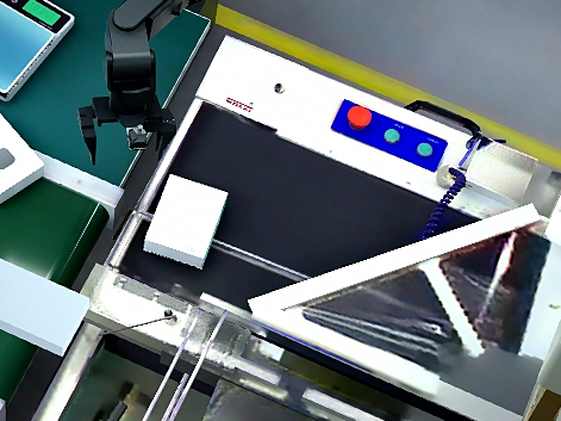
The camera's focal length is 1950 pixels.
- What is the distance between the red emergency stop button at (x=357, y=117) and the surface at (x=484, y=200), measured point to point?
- Around 0.25 meters
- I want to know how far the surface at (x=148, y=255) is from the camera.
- Around 3.10 meters
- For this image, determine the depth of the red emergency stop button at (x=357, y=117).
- Around 3.24 meters
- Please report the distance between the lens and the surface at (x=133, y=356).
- Around 3.21 meters
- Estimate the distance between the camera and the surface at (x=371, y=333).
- Around 3.04 meters
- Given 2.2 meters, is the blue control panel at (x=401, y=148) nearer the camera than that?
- No
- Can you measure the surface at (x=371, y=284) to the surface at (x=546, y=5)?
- Around 1.59 meters
